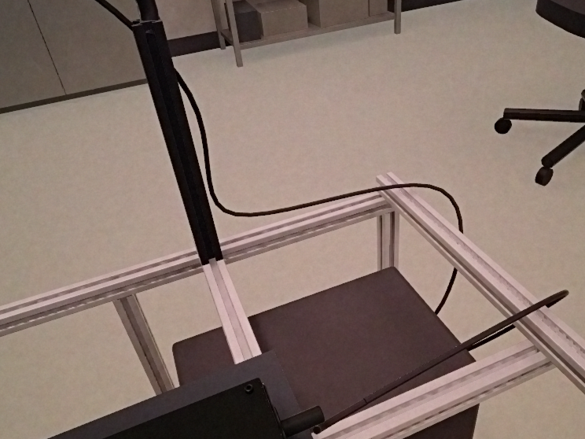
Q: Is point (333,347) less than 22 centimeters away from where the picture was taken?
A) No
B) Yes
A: A
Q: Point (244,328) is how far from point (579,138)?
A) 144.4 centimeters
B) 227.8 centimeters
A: A
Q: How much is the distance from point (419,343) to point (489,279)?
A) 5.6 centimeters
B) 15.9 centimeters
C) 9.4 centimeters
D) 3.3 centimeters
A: C
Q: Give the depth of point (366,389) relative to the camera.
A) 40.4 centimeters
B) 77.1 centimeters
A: A
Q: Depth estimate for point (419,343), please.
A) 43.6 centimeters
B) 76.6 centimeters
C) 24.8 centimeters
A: A
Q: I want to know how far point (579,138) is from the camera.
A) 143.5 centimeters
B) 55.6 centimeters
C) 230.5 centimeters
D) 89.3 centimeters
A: A
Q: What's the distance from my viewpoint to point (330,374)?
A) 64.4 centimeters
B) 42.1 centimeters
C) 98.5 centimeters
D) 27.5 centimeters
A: B
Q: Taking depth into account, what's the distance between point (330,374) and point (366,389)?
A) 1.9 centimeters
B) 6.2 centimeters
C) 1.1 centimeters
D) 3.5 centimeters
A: D
